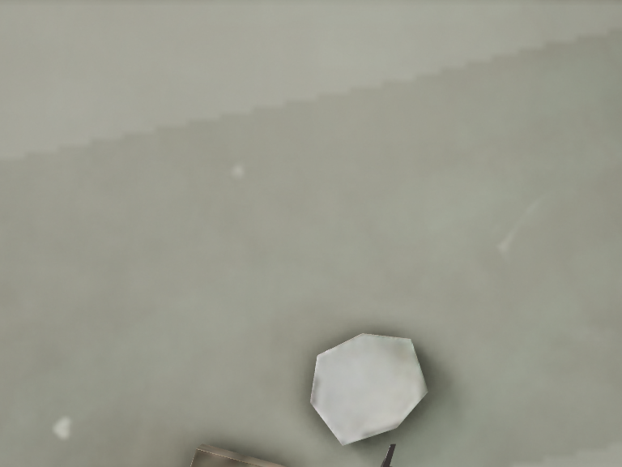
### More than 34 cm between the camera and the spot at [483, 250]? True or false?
false

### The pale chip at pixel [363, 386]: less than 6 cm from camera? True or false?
false

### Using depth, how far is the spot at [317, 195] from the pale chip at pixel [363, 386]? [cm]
4.3 cm

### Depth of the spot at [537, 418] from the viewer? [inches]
5.6 in

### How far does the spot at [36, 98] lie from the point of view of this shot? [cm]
15.5 cm

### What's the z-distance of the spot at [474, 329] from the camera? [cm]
14.4 cm

